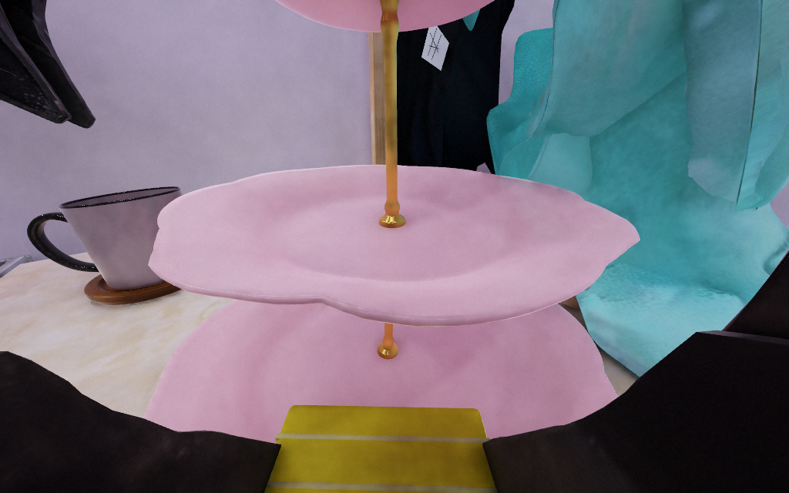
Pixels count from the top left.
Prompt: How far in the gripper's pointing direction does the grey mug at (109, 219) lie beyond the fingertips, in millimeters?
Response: Approx. 148mm.

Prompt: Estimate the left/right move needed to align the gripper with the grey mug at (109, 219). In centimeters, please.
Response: Left: 25.0cm.

